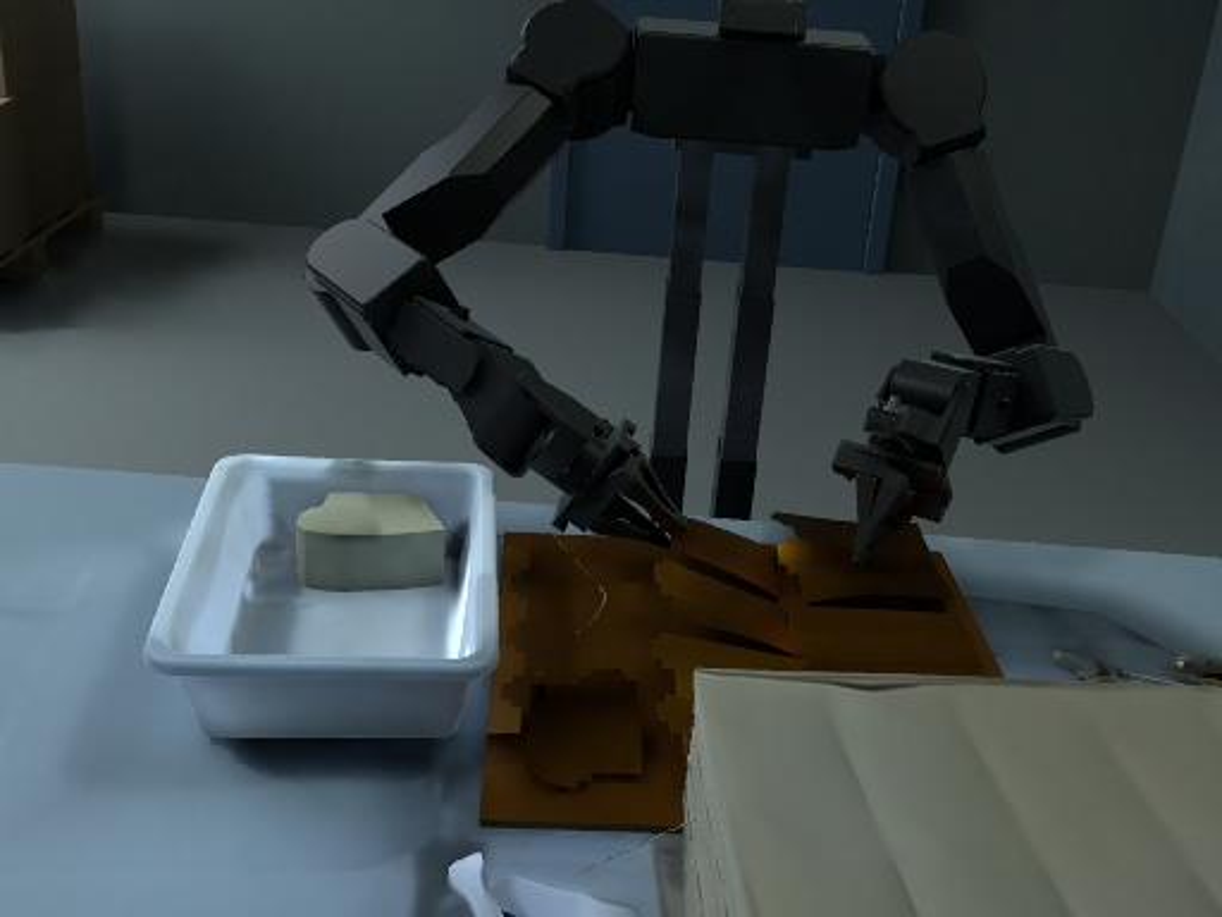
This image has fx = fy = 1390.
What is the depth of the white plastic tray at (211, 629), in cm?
102.3
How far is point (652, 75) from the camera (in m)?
1.54
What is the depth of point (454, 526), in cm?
126.8
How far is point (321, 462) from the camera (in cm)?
124.5
